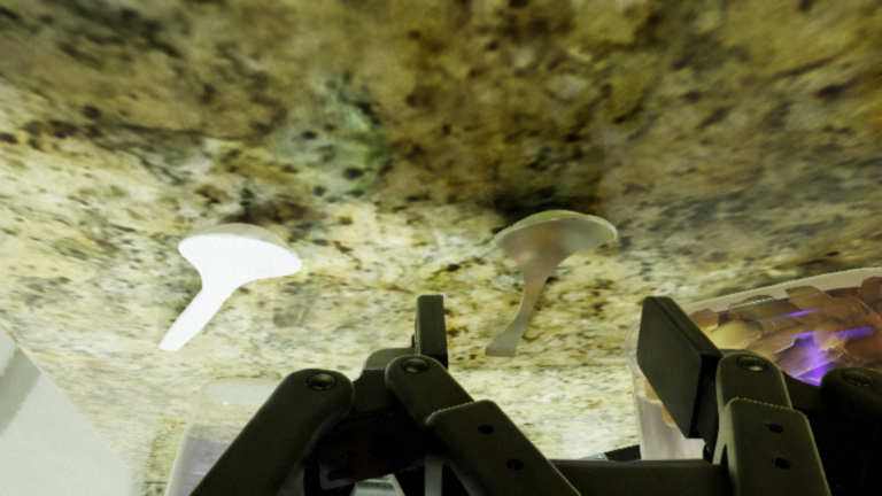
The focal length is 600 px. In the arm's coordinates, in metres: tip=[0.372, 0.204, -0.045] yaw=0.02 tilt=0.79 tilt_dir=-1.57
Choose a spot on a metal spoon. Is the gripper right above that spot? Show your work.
Metal spoon: at (533, 240)
Spot straight below the gripper: (532, 230)
Gap right in the image ≈ 0.002 m
Gap up in the image ≈ -0.006 m
Image right, in the arm's axes = (cos(yaw), sin(yaw)) = (cos(0.02), sin(0.02)) = (1.000, 0.020)
Image up, in the arm's axes = (-sin(yaw), cos(yaw)) = (-0.020, 1.000)
Move = gap right · image right + gap up · image up = 0.002 · (1.000, 0.020) + (-0.006) · (-0.020, 1.000) = (0.002, -0.006) m
Goal = tip + move = (0.372, 0.204) + (0.002, -0.006) = (0.374, 0.198) m
Length of the move = √(0.002² + (-0.006)²) = 0.006 m
Lined up (within 0.02 m)? 0.006 < 0.02, so yes
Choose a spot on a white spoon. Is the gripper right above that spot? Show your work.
White spoon: at (216, 263)
Spot straight below the gripper: (532, 230)
Gap right in the image ≈ -0.104 m
Gap up in the image ≈ -0.023 m
Image right, in the arm's axes = (cos(yaw), sin(yaw)) = (cos(0.02), sin(0.02)) = (1.000, 0.020)
Image up, in the arm's axes = (-sin(yaw), cos(yaw)) = (-0.020, 1.000)
Move = gap right · image right + gap up · image up = -0.104 · (1.000, 0.020) + (-0.023) · (-0.020, 1.000) = (-0.104, -0.025) m
Goal = tip + move = (0.372, 0.204) + (-0.104, -0.025) = (0.268, 0.179) m
Length of the move = √((-0.104)² + (-0.025)²) = 0.107 m
Lined up (within 0.02 m)? 0.107 ≥ 0.02, so no
